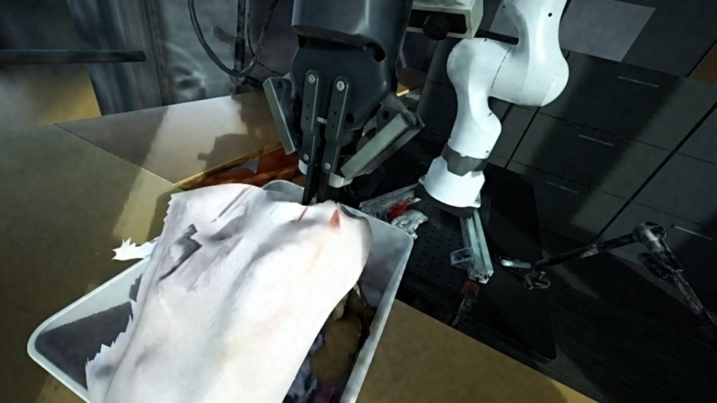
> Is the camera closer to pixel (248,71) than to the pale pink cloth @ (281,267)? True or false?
False.
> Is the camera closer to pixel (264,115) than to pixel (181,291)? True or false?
False.
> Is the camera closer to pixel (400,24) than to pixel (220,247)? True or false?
True.
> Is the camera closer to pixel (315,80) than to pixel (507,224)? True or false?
True.
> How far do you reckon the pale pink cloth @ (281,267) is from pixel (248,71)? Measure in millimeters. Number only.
269
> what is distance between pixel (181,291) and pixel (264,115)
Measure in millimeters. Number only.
1185
